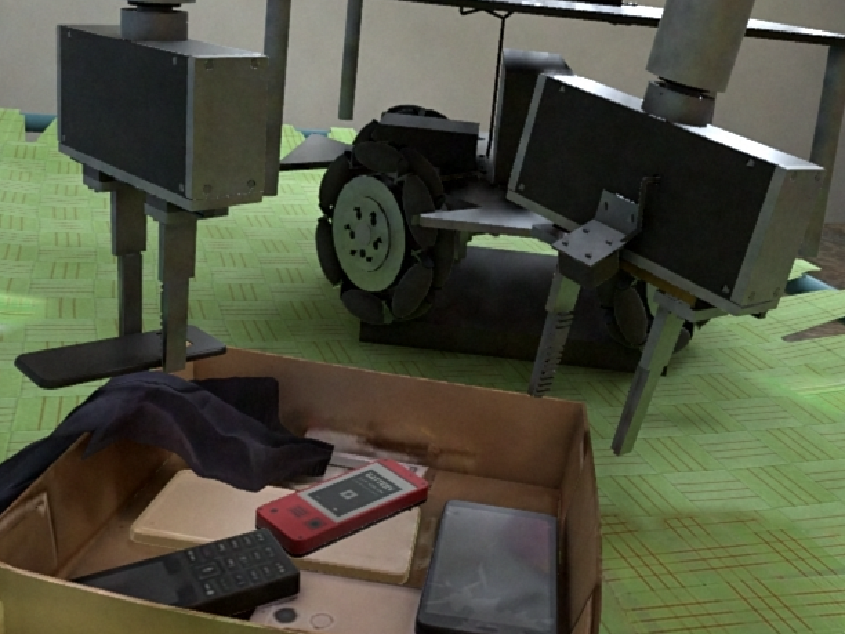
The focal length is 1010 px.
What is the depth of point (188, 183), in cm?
49.9
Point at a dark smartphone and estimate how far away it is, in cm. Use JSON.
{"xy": [468, 598], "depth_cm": 55.4}
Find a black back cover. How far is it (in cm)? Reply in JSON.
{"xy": [134, 347], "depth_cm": 58.6}
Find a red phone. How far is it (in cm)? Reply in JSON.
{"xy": [387, 491], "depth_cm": 65.5}
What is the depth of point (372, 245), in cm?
94.5
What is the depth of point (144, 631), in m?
0.465
